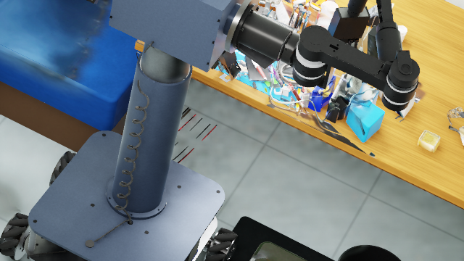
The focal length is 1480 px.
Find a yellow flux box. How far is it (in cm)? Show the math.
Location: (431, 139)
Edges: (419, 136), (438, 145)
Span in pixels = sqrt((438 - 419)^2 + (145 - 136)^2) = 21 px
Actual span ≈ 6.5 cm
Depth = focal length * actual span / span in pixels = 1480 * 6.5 / 21 = 458.1 cm
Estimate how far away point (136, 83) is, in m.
4.147
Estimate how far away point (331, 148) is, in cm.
521.6
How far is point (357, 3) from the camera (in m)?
4.057
